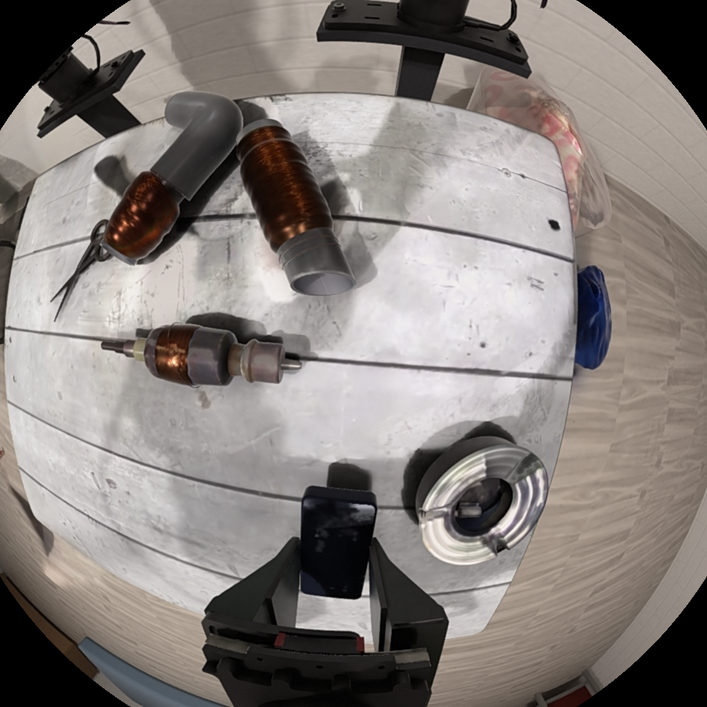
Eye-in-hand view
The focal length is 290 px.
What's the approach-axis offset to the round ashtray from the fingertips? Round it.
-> 0.01 metres.
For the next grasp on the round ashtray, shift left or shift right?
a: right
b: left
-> a
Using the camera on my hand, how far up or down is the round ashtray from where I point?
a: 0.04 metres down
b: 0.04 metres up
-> b
